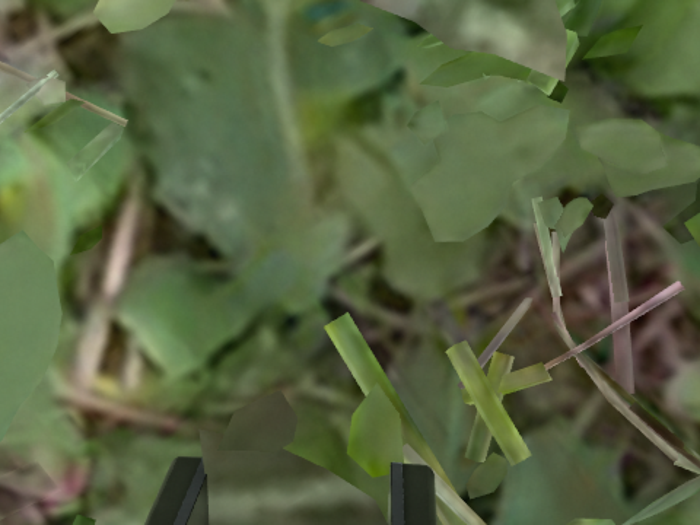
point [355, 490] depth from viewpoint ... 0.152 m.
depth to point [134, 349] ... 0.316 m.
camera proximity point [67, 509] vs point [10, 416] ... Point [10, 416].
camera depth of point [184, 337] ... 0.320 m.
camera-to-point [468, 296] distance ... 0.348 m.
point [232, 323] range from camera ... 0.324 m.
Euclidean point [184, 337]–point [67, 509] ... 0.074 m.
